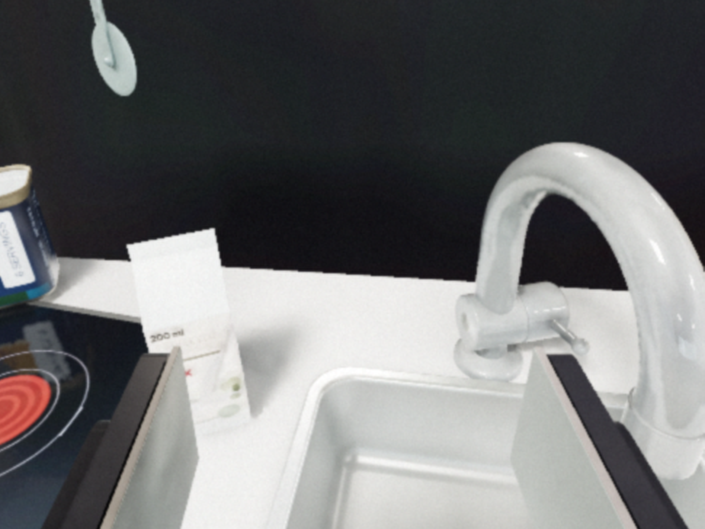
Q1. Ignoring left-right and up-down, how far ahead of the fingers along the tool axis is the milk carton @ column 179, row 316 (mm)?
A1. 97

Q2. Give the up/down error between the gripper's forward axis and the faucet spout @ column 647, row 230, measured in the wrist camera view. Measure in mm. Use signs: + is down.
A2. -9

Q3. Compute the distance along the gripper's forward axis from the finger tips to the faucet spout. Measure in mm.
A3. 53

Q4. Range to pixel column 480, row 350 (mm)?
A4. 285

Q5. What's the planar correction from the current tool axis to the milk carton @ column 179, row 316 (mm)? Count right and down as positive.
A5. (-73, 60)

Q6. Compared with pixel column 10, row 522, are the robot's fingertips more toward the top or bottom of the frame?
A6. top

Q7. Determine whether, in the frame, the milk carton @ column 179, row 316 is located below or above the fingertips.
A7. above

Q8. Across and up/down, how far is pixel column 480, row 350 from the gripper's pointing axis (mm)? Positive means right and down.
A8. (77, 114)

